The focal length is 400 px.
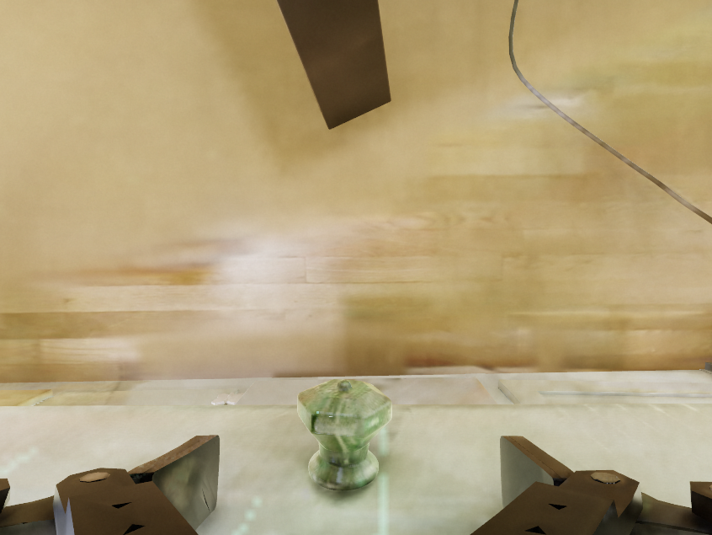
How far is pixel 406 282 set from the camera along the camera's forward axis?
886 millimetres

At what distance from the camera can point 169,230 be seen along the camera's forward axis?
0.90 meters

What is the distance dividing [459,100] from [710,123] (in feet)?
1.80

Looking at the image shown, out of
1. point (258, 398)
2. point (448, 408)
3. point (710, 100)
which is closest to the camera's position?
point (448, 408)

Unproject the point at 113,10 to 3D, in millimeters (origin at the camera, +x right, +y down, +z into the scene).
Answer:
(-503, -534, 880)

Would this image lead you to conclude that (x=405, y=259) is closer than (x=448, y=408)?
No

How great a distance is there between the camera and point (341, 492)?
12.5 cm

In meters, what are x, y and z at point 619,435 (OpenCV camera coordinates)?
(0.108, 0.069, 0.157)

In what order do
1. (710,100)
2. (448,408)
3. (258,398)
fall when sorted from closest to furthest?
(448,408)
(258,398)
(710,100)

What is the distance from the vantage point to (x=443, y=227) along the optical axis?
0.88 m

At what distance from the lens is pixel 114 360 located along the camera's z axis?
3.025 ft

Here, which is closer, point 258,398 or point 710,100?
point 258,398

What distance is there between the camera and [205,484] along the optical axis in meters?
0.11

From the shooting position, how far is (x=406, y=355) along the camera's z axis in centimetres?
89.5

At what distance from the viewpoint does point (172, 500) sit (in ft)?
0.31

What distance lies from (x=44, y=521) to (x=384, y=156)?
85.9 cm

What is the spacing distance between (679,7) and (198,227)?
3.707 feet

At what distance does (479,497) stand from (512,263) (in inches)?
32.27

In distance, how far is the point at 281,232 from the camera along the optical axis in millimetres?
891

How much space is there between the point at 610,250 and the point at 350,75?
0.67 m

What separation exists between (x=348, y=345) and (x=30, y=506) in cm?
83.3

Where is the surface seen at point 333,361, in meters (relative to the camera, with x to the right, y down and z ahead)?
(-0.049, 0.212, 0.903)
